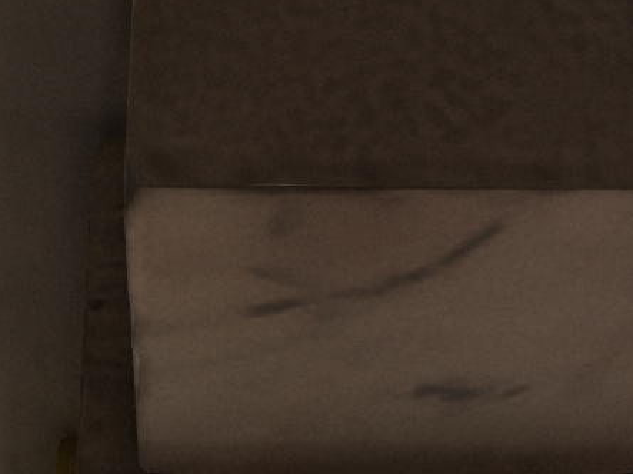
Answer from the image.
Question: How far is the smallest light wooden cube near (x=549, y=90) from where the picture was taken?
1: 18.6 inches
2: 9.8 inches
3: 5.2 inches
Answer: 3: 5.2 inches

Question: Is it the point at (x=32, y=102) or the point at (x=207, y=142) that's closer to the camera?
1: the point at (x=32, y=102)
2: the point at (x=207, y=142)
Answer: 2: the point at (x=207, y=142)

Question: How far off is the point at (x=190, y=0) from whoever took this picture?
1: 3.0 inches
2: 5.2 inches
Answer: 2: 5.2 inches

